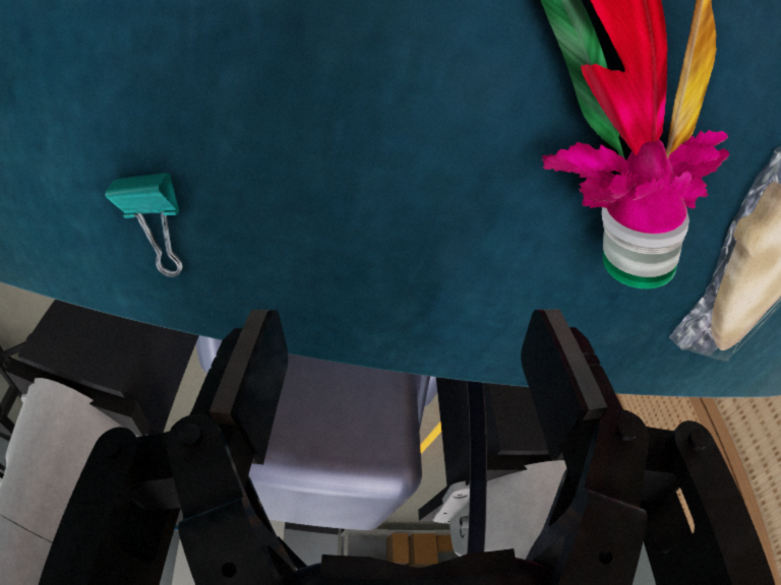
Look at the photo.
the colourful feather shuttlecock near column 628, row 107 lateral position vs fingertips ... 0.081 meters to the right.
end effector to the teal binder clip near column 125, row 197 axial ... 0.056 meters.
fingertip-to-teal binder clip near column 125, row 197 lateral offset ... 0.123 meters to the left.
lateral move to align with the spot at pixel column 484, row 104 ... 0.031 meters to the right.
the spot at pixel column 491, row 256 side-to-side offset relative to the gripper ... 0.044 meters to the right.
